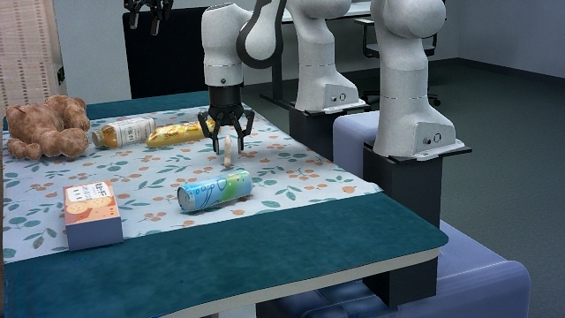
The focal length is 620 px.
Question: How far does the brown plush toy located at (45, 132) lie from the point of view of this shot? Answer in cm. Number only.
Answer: 157

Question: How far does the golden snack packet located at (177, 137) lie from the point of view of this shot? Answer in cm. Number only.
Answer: 163

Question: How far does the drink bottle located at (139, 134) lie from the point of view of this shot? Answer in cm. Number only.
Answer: 165

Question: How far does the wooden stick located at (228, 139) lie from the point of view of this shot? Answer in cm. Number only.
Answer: 162

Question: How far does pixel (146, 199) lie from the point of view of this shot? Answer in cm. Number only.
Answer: 128

